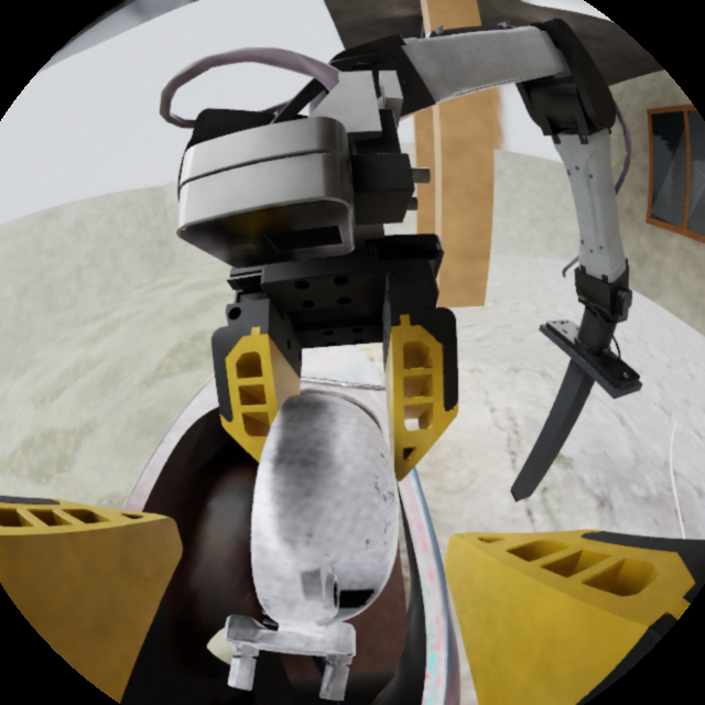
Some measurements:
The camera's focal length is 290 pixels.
Of the rounded grey metal component seen at (349, 468) and the point at (584, 177), which has the smaller depth?
the rounded grey metal component seen at (349, 468)

Of the point at (262, 544) and the point at (372, 662), which has the smaller depth?
the point at (262, 544)

How distant is the point at (457, 74) from the rounded grey metal component seen at (349, 468)?
~24.6 cm

Compute the norm of the vector from the point at (245, 400) to the point at (398, 250).
~9.1 cm

What distance is there between the point at (372, 662) and the point at (584, 177)?
~68.2 cm

